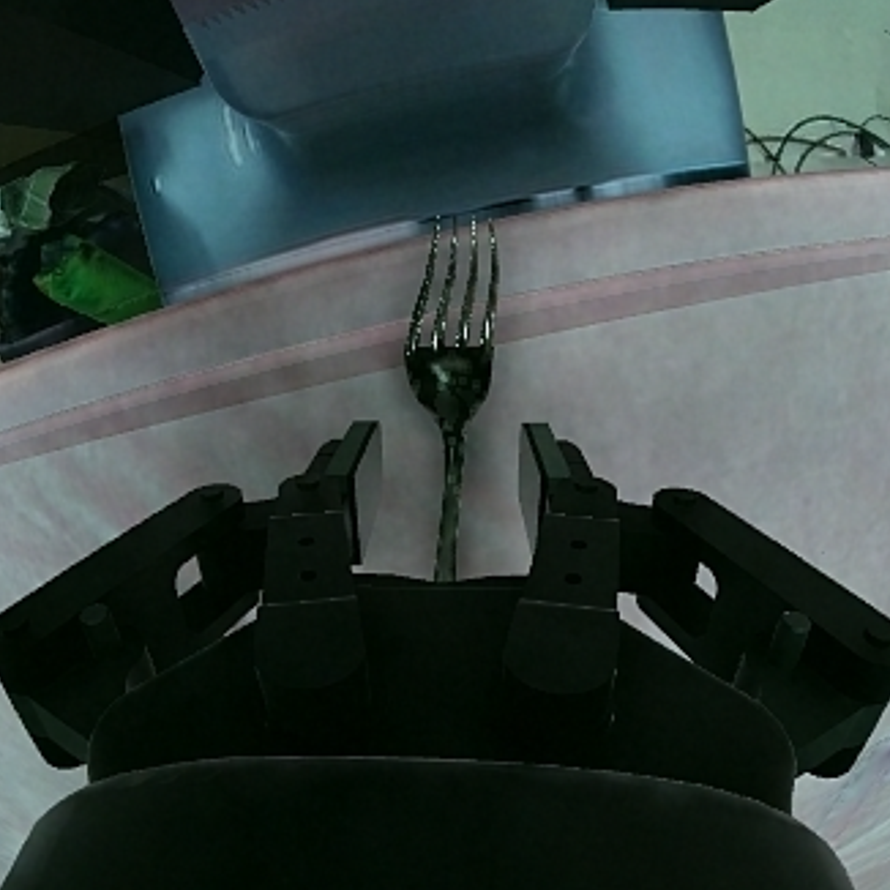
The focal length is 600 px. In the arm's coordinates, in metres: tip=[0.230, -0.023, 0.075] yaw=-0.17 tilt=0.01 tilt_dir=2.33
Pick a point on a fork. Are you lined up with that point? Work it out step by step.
Fork: at (454, 386)
Going straight down, the gripper lands at: (452, 432)
Gap right in the picture ~ 0.000 m
Gap up in the picture ~ 0.016 m
Picture right, in the arm's axes = (cos(yaw), sin(yaw)) = (cos(-0.17), sin(-0.17)) = (0.986, -0.169)
Picture up, in the arm's axes = (-sin(yaw), cos(yaw)) = (0.169, 0.986)
Move = gap right * picture right + gap up * picture up = 0.000 * (0.986, -0.169) + 0.016 * (0.169, 0.986) = (0.003, 0.016) m
Goal = tip + move = (0.230, -0.023) + (0.003, 0.016) = (0.233, -0.007) m
Length of the move = sqrt(0.003**2 + 0.016**2) = 0.016 m
Lined up (within 0.02 m)? 0.016 < 0.02, so yes
